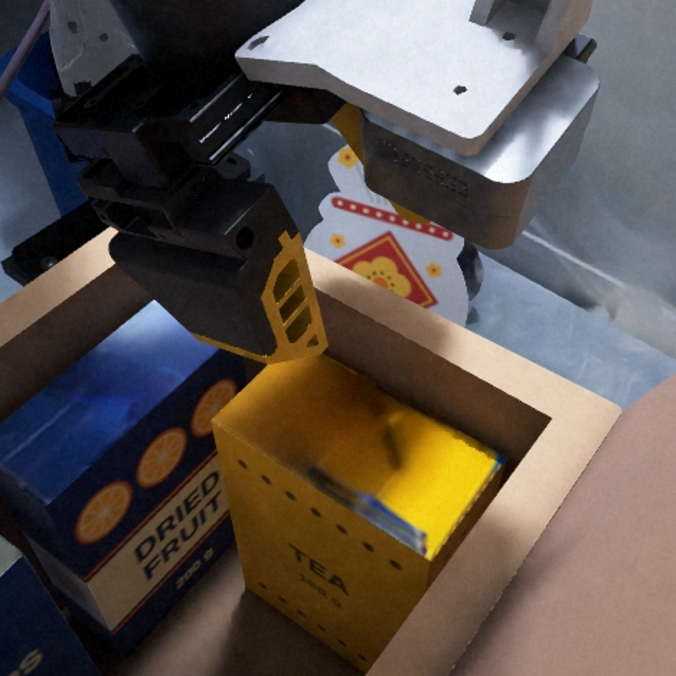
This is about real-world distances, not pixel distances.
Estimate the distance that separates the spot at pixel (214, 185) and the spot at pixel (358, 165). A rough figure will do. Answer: approximately 31 cm
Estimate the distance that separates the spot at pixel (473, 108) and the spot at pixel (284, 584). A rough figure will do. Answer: approximately 31 cm
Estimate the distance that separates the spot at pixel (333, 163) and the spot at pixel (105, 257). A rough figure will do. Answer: approximately 21 cm
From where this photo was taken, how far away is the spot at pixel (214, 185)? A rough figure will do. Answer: approximately 22 cm
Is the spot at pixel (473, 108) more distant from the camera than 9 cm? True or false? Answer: true
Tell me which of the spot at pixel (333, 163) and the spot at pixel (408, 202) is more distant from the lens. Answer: the spot at pixel (333, 163)
